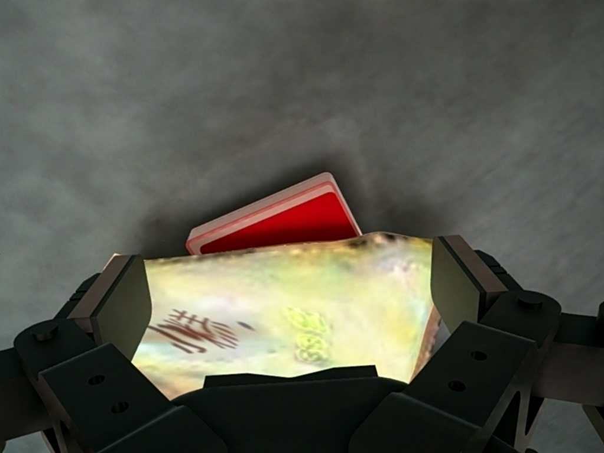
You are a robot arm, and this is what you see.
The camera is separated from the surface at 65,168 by 0.239 metres.
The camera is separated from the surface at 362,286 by 0.209 metres.
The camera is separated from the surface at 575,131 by 0.235 metres.
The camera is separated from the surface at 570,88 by 0.227 metres.
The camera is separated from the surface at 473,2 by 0.210 metres.
